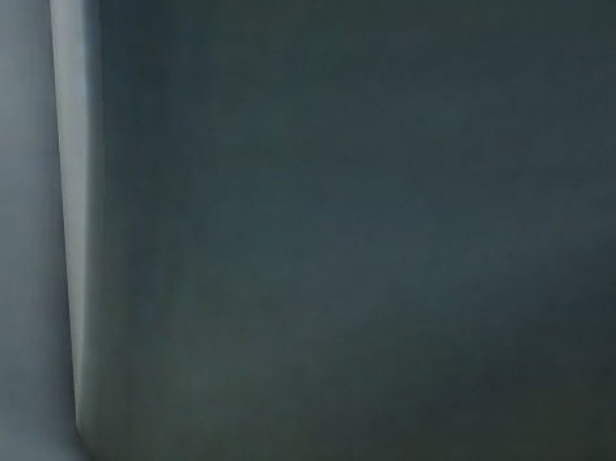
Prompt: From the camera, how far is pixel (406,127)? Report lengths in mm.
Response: 90 millimeters

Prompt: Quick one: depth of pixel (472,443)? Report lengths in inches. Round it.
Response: 4 inches

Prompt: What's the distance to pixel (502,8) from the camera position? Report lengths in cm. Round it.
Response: 8 centimeters

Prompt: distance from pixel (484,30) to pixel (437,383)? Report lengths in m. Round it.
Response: 0.03 meters

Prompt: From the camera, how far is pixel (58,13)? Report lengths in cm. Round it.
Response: 13 centimeters

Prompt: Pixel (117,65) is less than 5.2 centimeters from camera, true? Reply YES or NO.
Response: NO

